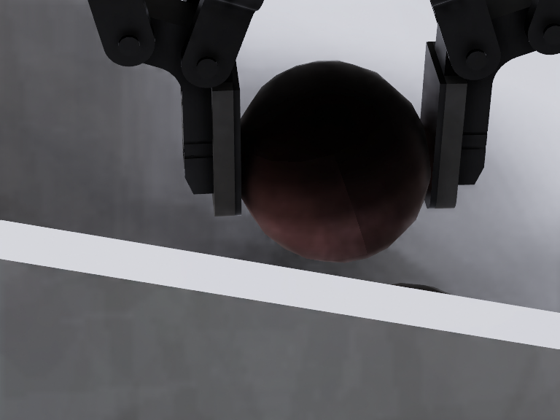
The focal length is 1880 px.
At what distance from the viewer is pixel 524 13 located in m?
0.445

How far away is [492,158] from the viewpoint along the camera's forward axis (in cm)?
57.2

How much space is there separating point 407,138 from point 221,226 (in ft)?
0.237

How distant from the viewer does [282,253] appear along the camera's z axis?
0.500 metres

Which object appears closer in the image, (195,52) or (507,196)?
(195,52)

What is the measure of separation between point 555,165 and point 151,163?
5.29 inches

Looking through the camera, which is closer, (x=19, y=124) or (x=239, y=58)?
(x=19, y=124)

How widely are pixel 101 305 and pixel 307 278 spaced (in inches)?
1.18

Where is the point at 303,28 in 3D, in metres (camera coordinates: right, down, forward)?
(0.008, -0.059, 0.610)

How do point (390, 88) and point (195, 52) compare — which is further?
point (390, 88)

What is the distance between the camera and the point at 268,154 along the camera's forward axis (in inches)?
17.78

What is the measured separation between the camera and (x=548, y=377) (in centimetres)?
27.3

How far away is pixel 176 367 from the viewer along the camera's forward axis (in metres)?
0.266

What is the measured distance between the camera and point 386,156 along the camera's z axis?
0.445m

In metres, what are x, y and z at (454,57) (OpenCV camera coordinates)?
(0.041, -0.036, 0.444)

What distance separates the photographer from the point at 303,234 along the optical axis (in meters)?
0.449
